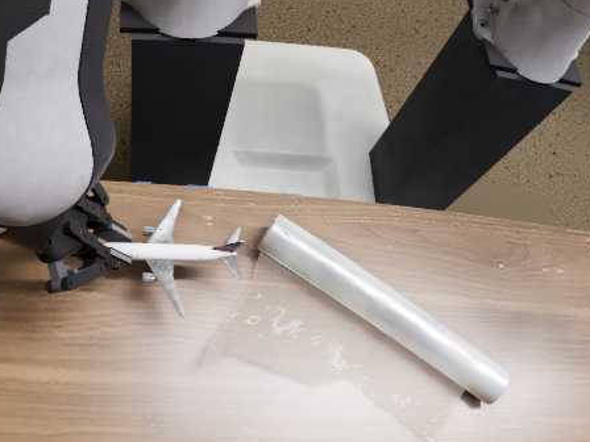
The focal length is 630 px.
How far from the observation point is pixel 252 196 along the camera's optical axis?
0.703 meters

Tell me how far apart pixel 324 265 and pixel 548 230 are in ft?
1.116

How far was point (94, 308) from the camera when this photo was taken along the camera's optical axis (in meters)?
0.613

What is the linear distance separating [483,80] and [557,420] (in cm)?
48.0

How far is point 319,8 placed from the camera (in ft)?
6.482

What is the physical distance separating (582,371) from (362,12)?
154.7 centimetres

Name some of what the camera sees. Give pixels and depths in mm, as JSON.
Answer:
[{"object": "clear plastic wrap", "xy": [283, 337], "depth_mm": 650}]

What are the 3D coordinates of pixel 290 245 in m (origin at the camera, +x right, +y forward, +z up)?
(-0.005, 0.645, -0.025)

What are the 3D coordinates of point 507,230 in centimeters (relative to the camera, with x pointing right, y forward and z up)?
(26.9, 77.5, -0.6)

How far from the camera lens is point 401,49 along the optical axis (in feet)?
6.530

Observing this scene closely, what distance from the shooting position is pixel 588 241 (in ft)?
2.646

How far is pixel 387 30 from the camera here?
200.9 cm

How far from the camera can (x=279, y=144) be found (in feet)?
4.342

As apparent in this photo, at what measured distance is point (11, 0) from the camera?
225mm
